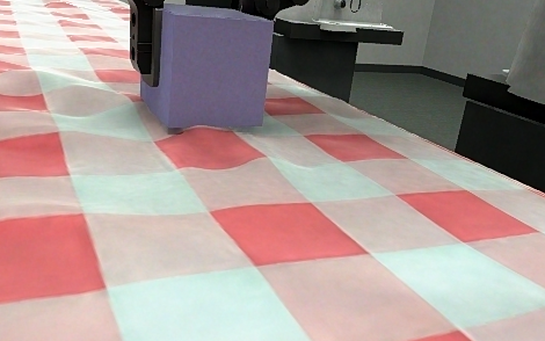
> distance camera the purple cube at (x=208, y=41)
25.5 centimetres
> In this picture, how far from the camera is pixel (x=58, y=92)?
30.7 centimetres
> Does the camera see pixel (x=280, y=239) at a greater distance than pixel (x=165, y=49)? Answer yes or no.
No
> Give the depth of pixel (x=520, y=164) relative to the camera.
43.4 centimetres
